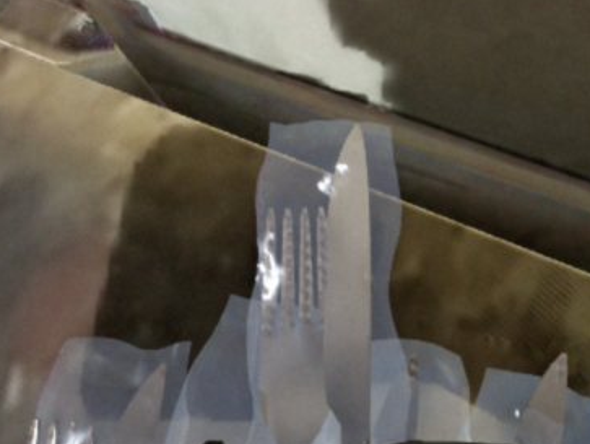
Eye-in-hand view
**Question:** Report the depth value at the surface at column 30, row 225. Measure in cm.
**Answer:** 17.7 centimetres.

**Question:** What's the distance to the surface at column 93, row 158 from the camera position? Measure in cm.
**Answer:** 18.0 centimetres.

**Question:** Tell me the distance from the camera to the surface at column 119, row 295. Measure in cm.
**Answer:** 16.8 centimetres.

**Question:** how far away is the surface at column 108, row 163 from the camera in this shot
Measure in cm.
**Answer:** 17.9 centimetres.

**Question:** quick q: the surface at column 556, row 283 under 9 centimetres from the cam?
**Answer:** No.

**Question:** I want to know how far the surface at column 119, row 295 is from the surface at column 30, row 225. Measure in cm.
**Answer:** 4.0 centimetres.

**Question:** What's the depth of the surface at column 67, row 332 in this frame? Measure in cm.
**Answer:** 16.8 centimetres.

